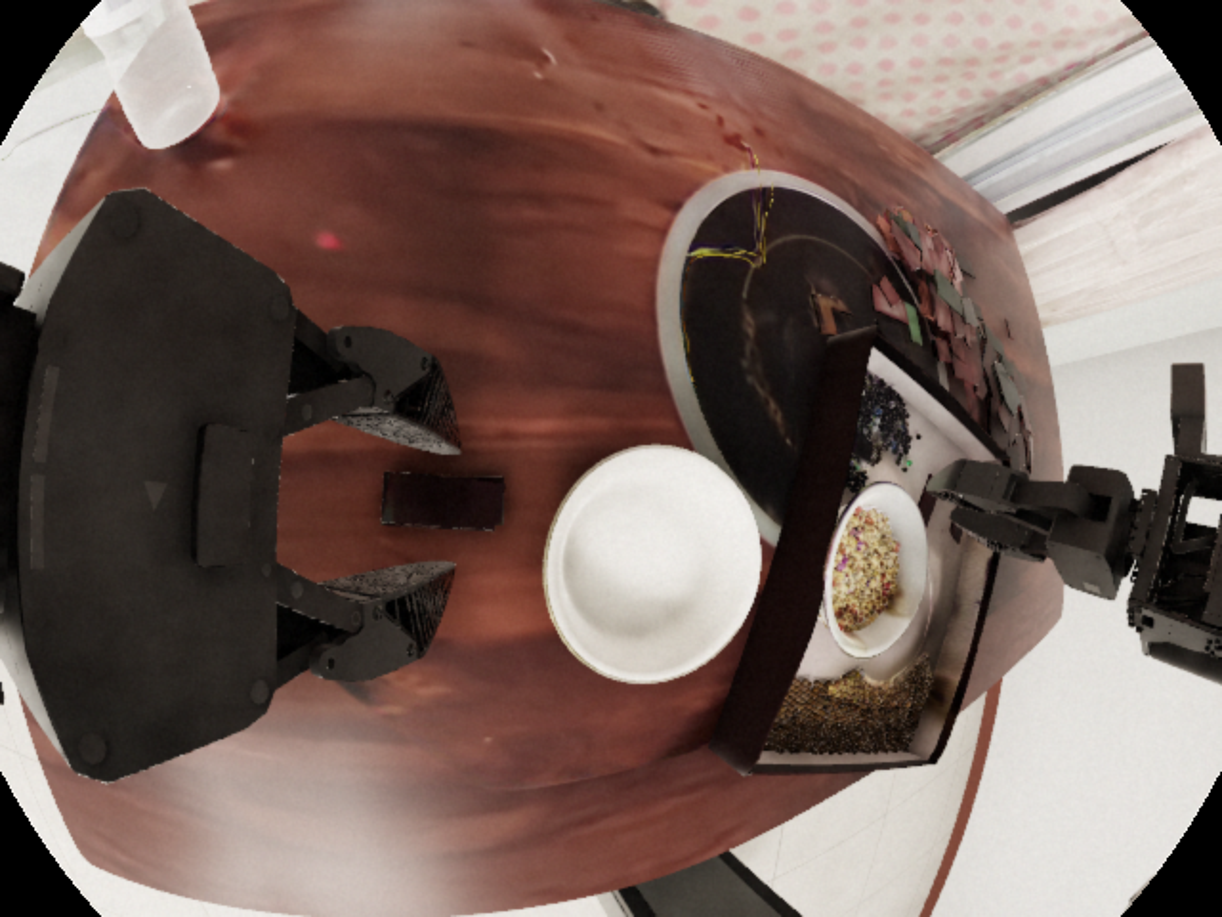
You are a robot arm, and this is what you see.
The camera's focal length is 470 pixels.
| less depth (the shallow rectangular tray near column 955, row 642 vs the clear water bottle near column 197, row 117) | The clear water bottle. |
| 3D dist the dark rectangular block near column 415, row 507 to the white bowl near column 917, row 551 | 12.3 inches. |
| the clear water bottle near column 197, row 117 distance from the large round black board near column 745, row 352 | 15.7 inches. |
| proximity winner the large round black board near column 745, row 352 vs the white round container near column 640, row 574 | The white round container. |
